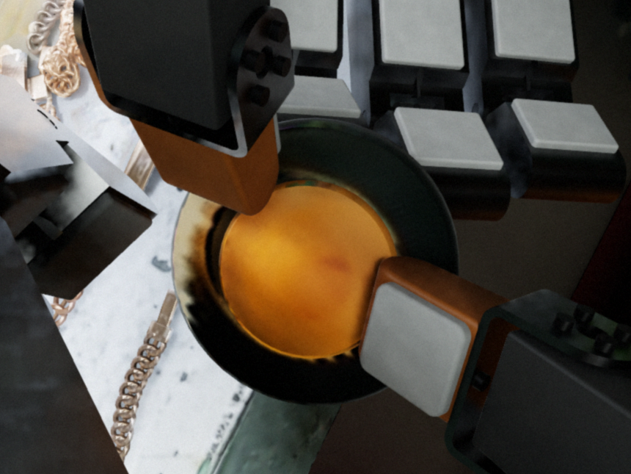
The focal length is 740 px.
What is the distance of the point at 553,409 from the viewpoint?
0.461 ft

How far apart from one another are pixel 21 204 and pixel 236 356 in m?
0.099

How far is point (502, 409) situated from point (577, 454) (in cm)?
1.8

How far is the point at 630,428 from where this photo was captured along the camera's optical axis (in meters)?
0.128

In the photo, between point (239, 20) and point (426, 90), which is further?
point (426, 90)

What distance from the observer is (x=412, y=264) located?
0.174 m

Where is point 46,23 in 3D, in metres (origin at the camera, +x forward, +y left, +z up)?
(0.325, 0.120, 0.095)

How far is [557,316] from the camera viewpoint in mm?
144

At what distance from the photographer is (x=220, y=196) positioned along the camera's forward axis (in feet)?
0.552

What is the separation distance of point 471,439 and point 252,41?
3.81 inches

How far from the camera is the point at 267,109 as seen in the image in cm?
14.4

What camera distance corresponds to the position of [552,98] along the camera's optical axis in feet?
0.782

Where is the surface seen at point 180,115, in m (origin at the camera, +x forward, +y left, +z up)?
(0.139, 0.026, 0.023)

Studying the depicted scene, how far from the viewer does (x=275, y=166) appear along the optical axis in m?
0.174

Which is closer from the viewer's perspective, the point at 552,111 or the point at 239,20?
the point at 239,20

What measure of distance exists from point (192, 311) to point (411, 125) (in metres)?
0.079

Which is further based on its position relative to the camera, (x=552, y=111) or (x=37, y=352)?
(x=552, y=111)
